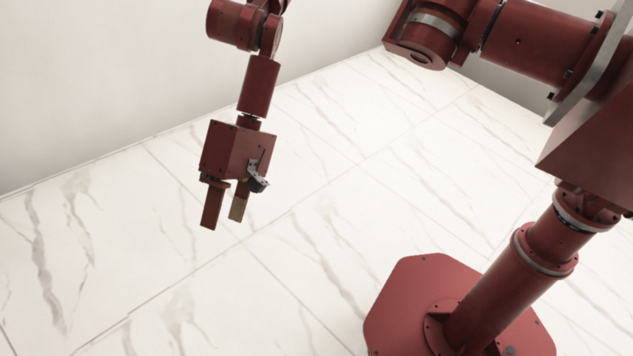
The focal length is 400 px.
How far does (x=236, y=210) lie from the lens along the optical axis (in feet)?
2.139

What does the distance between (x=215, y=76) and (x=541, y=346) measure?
6.116ft

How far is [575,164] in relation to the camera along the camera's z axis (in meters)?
0.636

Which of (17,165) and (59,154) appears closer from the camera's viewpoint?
(17,165)

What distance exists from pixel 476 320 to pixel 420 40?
833 mm

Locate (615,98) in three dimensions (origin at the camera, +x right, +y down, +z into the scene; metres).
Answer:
(0.349, -0.093, 0.465)

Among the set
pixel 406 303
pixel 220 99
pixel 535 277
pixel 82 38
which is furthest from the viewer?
pixel 220 99

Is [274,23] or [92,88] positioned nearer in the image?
[274,23]

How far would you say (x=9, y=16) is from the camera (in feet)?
4.326

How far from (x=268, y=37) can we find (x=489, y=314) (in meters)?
0.901

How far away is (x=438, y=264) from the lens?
4.724 ft

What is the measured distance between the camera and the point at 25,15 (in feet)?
4.429

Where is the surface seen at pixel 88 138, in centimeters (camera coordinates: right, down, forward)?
(-102.2, -17.9, 178.8)

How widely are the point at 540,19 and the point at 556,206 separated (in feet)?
1.451

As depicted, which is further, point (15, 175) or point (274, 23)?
point (15, 175)

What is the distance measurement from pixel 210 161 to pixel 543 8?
489 mm

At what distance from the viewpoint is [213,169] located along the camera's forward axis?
54.0cm

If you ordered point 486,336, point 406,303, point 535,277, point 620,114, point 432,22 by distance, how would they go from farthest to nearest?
point 406,303, point 486,336, point 535,277, point 432,22, point 620,114

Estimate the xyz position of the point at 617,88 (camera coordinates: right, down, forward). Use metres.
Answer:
(0.355, -0.106, 0.471)

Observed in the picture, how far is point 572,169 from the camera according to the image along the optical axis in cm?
65.3

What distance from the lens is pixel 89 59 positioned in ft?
5.223

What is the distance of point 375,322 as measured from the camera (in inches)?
48.93

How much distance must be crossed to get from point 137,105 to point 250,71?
151.5 cm
